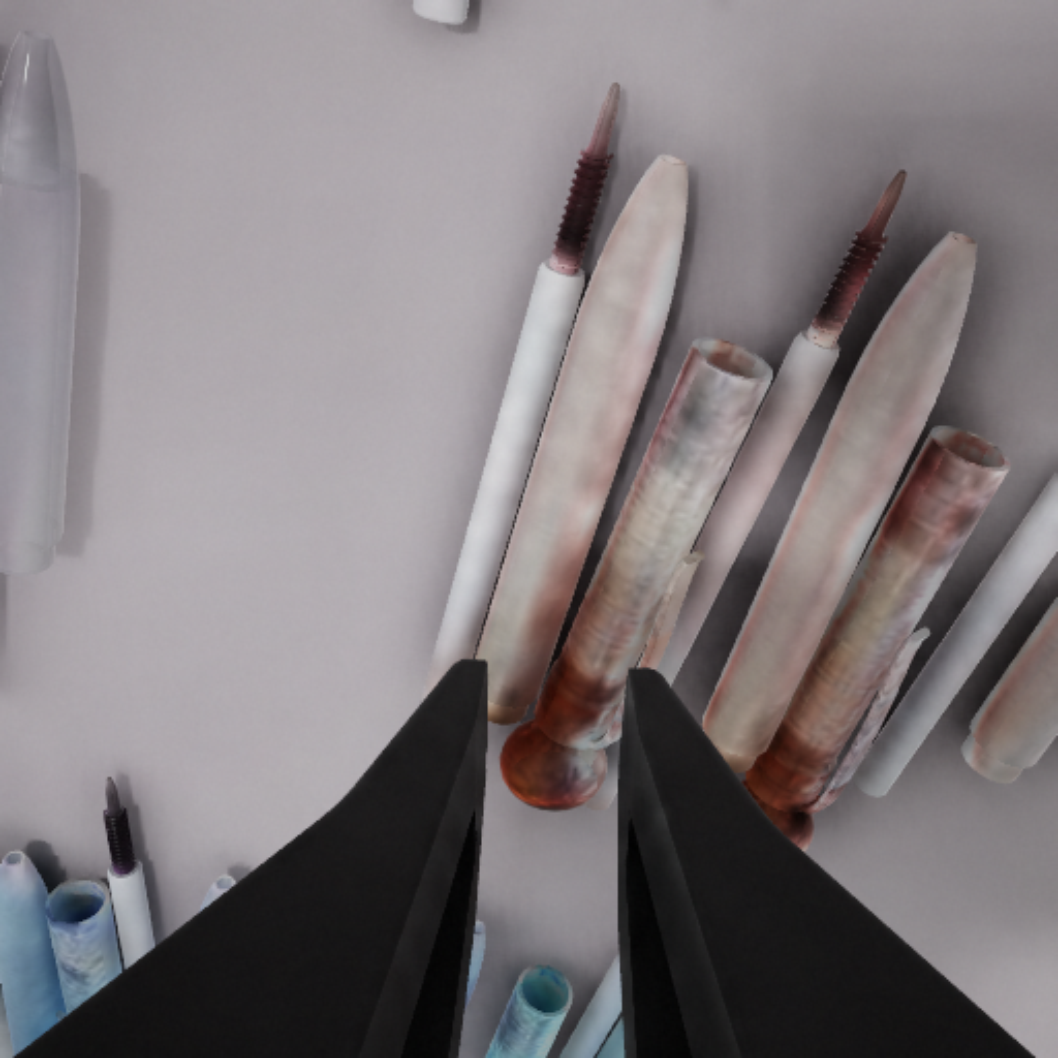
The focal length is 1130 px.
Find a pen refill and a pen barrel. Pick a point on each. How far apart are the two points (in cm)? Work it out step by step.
Pen refill: at (461, 610), depth ≈ 16.6 cm
Pen barrel: at (879, 379), depth ≈ 14.0 cm
Offset across the image ≈ 6.1 cm
Depth offset = 16.6 - 14.0 = 2.6 cm
Straight-line distance = √(offset across the image² + depth offset²) = √(6.1² + 2.6²) = 6.6 cm
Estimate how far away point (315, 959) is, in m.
0.061
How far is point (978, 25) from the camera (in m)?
0.126
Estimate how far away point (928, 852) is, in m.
0.200
